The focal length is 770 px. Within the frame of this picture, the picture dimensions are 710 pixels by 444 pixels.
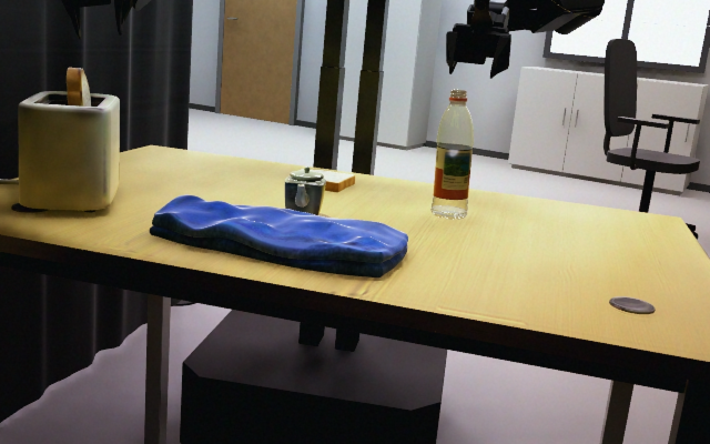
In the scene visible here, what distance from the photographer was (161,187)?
139.4cm

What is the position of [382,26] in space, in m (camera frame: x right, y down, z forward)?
(0.062, -0.446, 1.761)

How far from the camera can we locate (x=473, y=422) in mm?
2175

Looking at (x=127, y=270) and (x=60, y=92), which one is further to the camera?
(x=60, y=92)

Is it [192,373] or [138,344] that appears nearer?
[192,373]

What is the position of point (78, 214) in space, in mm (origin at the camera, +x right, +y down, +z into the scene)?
(-416, -11, 1162)

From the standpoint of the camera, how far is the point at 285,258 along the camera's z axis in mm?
1006

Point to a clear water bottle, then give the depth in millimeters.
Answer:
(452, 167), 1323 millimeters

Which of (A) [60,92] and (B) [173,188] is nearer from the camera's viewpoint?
(A) [60,92]

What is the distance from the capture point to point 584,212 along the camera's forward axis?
59.22 inches

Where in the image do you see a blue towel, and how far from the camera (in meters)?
(181, 214), 1.081 meters

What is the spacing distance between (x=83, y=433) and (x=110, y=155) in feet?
3.412

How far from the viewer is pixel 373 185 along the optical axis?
5.168 ft

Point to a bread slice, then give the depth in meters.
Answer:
(75, 80), 1.142 meters

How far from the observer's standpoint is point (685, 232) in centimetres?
141.2

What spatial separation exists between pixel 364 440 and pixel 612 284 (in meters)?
0.831

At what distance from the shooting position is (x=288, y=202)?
3.960 ft

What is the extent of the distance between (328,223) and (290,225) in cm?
5.4

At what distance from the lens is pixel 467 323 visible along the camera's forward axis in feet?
2.891

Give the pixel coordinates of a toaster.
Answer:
[73,160]

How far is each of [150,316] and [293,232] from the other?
887 mm
